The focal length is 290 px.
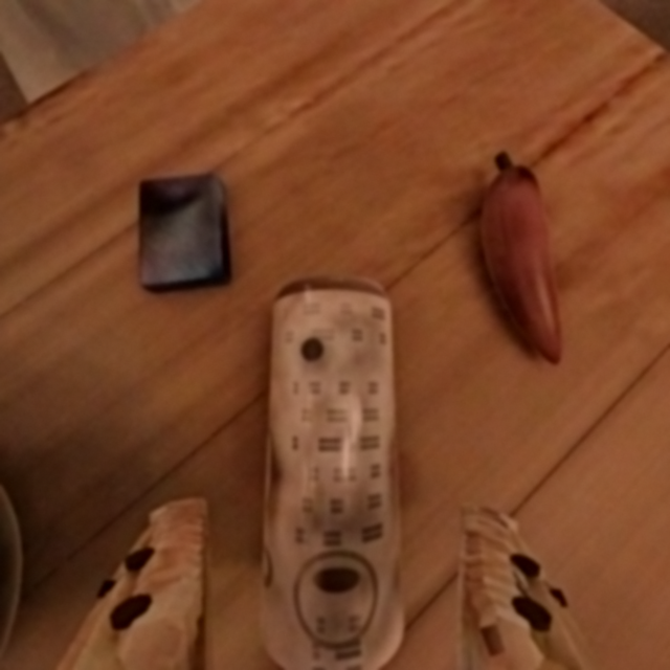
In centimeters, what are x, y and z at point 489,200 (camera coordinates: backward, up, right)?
(-19.1, 8.9, 10.3)

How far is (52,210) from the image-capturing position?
0.691 ft

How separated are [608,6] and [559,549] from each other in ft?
4.822

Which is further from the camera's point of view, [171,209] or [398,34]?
[398,34]

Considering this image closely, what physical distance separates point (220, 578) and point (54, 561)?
97mm

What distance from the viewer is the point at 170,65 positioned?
0.779 feet

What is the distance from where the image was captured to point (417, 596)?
16.4 cm

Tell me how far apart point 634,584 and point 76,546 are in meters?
0.326

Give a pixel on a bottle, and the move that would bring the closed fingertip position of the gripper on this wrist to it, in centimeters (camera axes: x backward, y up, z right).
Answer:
[326, 626], offset (3.3, -2.4, -0.3)

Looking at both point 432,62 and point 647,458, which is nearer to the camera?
point 647,458

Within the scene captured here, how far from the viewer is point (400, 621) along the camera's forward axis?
0.120 meters

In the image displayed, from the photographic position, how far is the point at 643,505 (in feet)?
0.572

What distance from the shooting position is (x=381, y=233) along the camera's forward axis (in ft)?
0.685

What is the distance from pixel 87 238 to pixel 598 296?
36.5cm

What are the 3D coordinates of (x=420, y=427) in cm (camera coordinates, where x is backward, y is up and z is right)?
(-18.2, -5.9, 5.4)

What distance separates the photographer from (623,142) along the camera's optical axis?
22.5cm

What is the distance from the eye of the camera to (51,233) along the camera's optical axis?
20.7 centimetres
